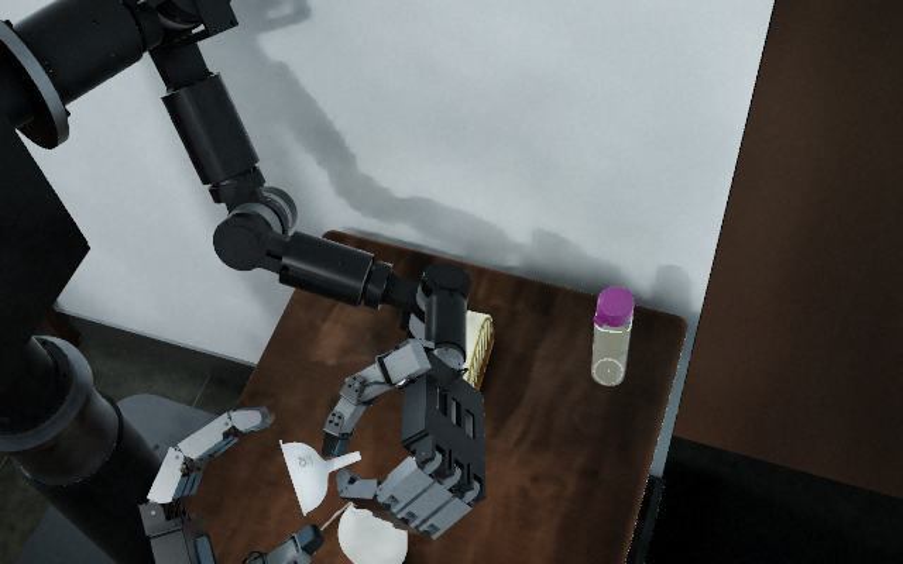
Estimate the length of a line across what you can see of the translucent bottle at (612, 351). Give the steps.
Physical size ≈ 4.8 cm
Endpoints: (592, 350), (627, 353)
Apparent size = √((627 - 592)² + (353 - 350)²) = 35 px
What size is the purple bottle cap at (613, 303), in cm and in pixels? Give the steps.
Physical size ≈ 5.4 cm
Endpoints: (613, 286), (613, 326)
Apparent size = 326 - 286 = 40 px
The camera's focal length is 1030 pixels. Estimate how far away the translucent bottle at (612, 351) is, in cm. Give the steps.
Distance = focal length × physical size / apparent size = 1030 × 4.8 / 35 = 141.3 cm
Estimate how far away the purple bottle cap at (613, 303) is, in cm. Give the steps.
Distance = focal length × physical size / apparent size = 1030 × 5.4 / 40 = 139.1 cm
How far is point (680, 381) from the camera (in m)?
1.82
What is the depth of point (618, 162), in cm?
138.9
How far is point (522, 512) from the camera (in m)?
1.43
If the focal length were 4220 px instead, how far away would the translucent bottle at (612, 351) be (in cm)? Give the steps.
Distance = focal length × physical size / apparent size = 4220 × 4.8 / 35 = 578.7 cm
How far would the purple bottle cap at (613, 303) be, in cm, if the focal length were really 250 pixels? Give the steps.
Distance = focal length × physical size / apparent size = 250 × 5.4 / 40 = 33.8 cm
